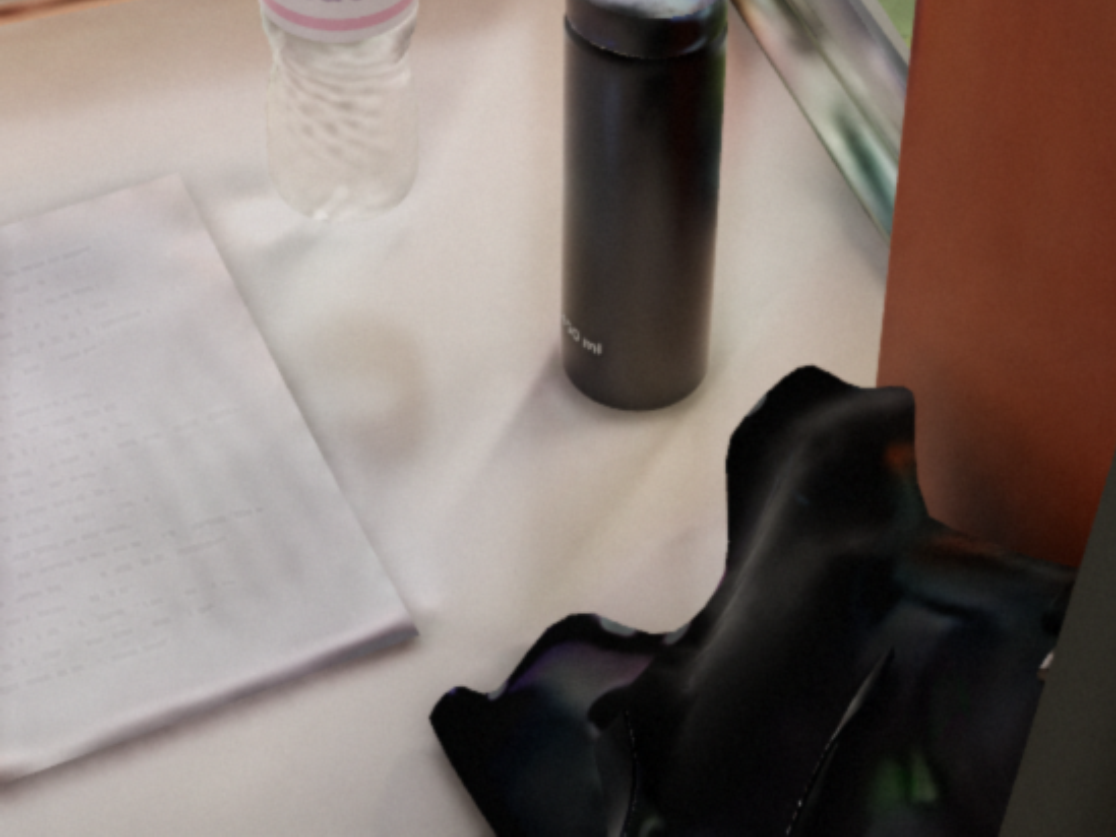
<question>how far between the clear water bottle at (352, 118) and the black thermos at (637, 269)</question>
<answer>16 centimeters</answer>
<question>In the real world, how wide is the black thermos at (637, 269)?</question>
<answer>6 centimeters</answer>
<question>From the camera, how far is the black thermos at (637, 269)?</question>
<answer>141 centimeters</answer>
